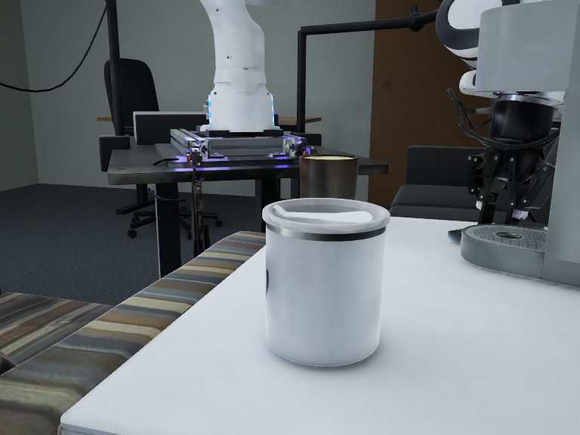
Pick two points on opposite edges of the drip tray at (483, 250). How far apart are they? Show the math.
Physical size ≈ 9.6 cm
Edges: (460, 241), (544, 254)
Apparent size = √((544 − 460)² + (254 − 241)²) = 85 px
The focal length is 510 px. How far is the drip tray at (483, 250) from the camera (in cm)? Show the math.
Depth = focal length × physical size / apparent size = 510 × 9.6 / 85 = 57.6 cm
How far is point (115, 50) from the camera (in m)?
1.359
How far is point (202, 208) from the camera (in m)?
0.974
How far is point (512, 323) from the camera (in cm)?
43.7
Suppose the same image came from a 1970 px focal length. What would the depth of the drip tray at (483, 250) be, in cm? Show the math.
Depth = focal length × physical size / apparent size = 1970 × 9.6 / 85 = 222.5 cm
